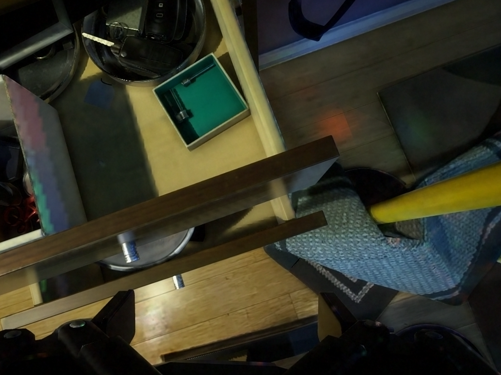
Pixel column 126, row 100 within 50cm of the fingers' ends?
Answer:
yep
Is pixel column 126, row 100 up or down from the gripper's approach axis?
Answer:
up
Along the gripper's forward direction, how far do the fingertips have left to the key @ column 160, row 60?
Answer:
approximately 19.5cm
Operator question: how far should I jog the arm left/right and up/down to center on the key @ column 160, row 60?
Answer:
left by 6.7cm, up by 16.9cm
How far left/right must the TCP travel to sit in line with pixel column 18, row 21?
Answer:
left by 21.4cm
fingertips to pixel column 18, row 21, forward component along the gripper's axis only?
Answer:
approximately 21.0cm
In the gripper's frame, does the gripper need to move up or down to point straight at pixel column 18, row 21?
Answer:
up
